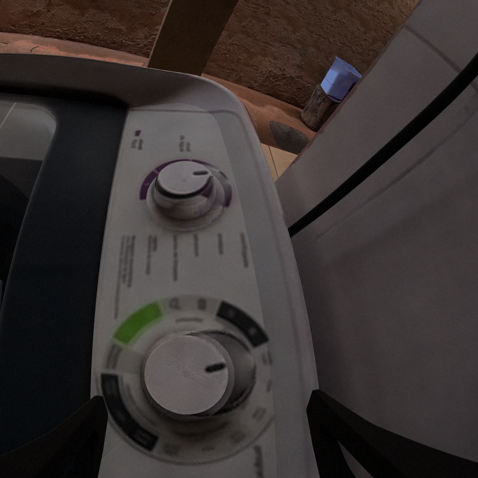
Prompt: gripper cam: up or down to line up with point (295, 438)?
Response: Should be down.

Prompt: how much further forward from the gripper tips to the white washer knob at (197, 360)
I need it in cm.
Response: About 4.3 cm, forward only.

Prompt: how far sideways is the white washer knob at (197, 360) from the tool tip
I need it in cm.
Response: Something like 0.4 cm to the left.

Prompt: How far away from the fingertips is point (99, 289) (cm)?
Response: It measures 11.5 cm.

Prompt: how far ahead of the gripper tips is point (295, 438) along its axis
I need it in cm.
Response: Around 1.6 cm forward.

